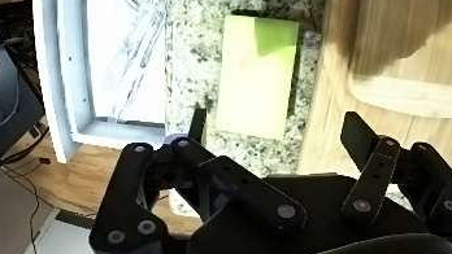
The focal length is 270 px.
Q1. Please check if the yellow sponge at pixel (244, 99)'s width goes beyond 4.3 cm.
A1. Yes.

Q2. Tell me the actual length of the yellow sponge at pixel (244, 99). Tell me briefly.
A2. Maybe 11.4 cm.

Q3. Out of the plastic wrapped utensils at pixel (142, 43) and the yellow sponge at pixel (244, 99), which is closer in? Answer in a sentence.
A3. The yellow sponge is nearer the lens.

